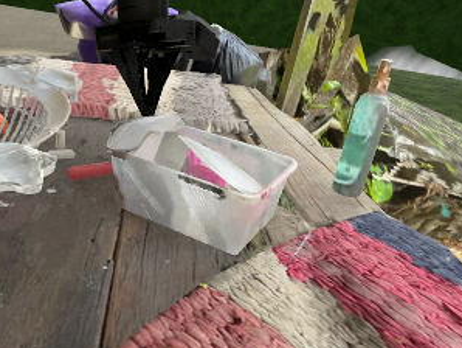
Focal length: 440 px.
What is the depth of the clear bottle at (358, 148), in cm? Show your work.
Real span ≈ 13.9 cm
Edge pixels: (343, 195), (382, 76)
Apparent span = √((382 − 343)² + (195 − 76)²) = 125 px
Distance from the camera = focal length × real span ÷ apparent span = 440 × 13.9 ÷ 125 = 48.9 cm
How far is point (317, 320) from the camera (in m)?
0.31
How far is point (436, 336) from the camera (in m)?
0.31
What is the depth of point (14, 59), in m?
0.90
